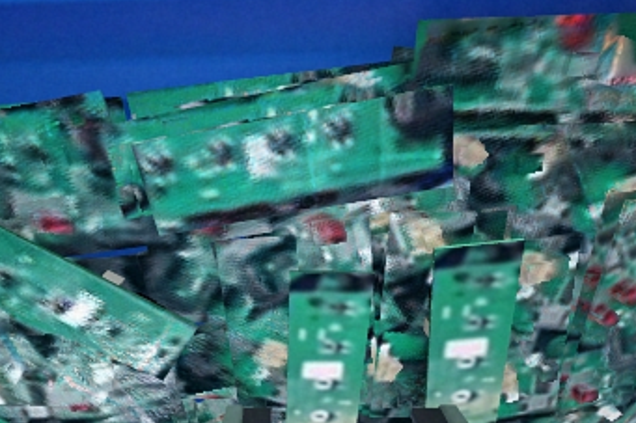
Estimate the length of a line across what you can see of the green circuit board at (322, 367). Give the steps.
Real size: about 2.6 cm
Edges: (287, 366), (363, 369)
Size in pixels = sqrt((363 - 287)^2 + (369 - 366)^2) = 76 px
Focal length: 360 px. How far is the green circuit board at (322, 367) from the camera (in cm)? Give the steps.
Depth = focal length * real size / size in pixels = 360 * 2.6 / 76 = 12.3 cm
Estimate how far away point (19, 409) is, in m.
0.145
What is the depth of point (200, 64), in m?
0.111
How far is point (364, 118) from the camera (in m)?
0.093
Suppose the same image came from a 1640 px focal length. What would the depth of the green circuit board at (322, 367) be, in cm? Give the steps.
Depth = focal length * real size / size in pixels = 1640 * 2.6 / 76 = 56.1 cm
